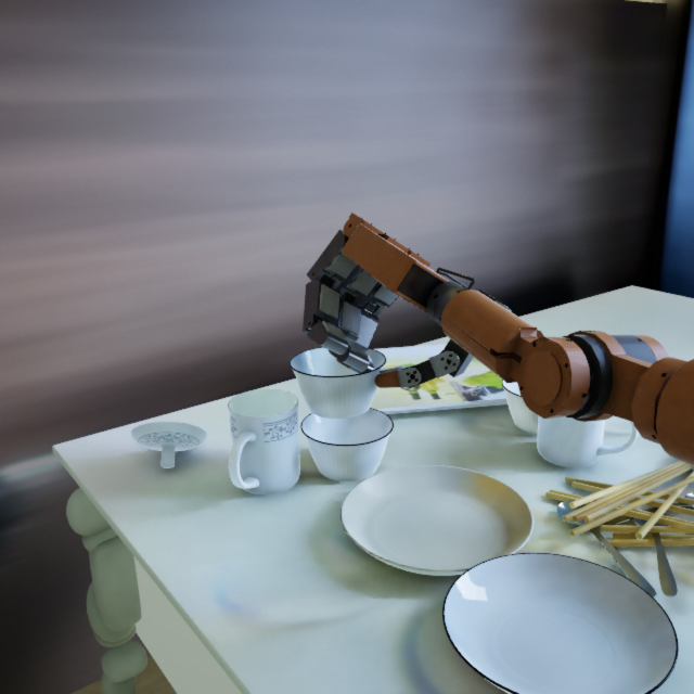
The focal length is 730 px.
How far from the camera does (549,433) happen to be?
0.886 metres

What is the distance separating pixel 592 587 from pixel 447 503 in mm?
197

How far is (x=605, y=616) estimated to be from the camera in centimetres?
62.5

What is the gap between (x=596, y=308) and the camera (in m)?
1.520

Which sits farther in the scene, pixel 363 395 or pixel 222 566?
pixel 363 395

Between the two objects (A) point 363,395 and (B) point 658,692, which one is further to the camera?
(A) point 363,395

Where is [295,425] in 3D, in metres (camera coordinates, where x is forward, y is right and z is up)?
(0.838, -0.059, -0.090)

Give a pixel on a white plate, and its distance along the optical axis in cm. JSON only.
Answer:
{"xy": [535, 601], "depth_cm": 64.9}

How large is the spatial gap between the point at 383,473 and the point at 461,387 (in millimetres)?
335

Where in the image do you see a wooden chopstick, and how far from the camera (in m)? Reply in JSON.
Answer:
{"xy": [659, 510], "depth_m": 0.745}

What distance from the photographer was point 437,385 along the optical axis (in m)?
1.137

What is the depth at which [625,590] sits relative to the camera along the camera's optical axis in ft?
2.069

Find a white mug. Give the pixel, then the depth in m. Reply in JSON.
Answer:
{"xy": [260, 429], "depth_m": 0.812}

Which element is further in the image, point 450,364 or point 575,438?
point 575,438

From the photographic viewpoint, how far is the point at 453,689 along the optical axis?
22.29 inches

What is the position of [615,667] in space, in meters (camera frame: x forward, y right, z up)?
(0.574, 0.210, -0.250)

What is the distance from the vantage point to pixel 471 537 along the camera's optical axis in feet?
2.460

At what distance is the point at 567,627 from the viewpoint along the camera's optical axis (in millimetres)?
620

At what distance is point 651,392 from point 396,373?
35.2cm

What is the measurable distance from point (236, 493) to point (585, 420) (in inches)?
16.88
